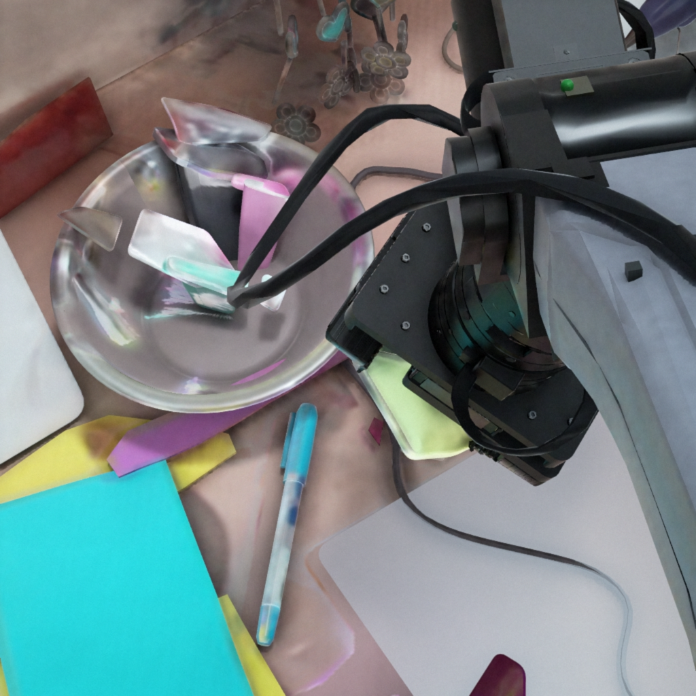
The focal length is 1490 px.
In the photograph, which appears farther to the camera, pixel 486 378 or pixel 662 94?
pixel 486 378

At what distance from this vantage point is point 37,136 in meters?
0.840

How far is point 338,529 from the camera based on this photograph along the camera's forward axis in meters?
0.742

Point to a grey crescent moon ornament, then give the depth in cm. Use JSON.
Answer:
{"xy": [376, 64], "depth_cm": 84.1}

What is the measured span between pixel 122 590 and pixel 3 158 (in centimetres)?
26.1

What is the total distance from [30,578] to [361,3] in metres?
0.353

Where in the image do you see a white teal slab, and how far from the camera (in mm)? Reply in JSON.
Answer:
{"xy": [164, 250], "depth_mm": 773}

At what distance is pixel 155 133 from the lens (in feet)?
2.600

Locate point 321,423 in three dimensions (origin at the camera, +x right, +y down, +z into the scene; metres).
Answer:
(-0.014, 0.039, 0.772)

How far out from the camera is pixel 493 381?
0.535 metres

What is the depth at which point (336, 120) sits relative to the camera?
869 mm

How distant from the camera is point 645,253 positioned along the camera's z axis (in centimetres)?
35.4

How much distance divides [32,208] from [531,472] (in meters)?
0.389

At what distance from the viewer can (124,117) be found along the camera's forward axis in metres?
0.879

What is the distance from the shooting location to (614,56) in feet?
1.542

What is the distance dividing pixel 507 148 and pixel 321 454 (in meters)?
0.385

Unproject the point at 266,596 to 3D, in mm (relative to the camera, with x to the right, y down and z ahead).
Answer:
(-39, 119, 716)

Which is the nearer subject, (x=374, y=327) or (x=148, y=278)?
(x=374, y=327)

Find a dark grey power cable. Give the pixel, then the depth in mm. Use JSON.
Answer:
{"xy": [541, 554], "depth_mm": 723}

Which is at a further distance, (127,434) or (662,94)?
(127,434)

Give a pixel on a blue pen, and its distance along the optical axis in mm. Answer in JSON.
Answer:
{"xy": [304, 418], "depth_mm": 761}

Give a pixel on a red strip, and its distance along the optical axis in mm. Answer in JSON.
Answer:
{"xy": [75, 138], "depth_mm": 855}
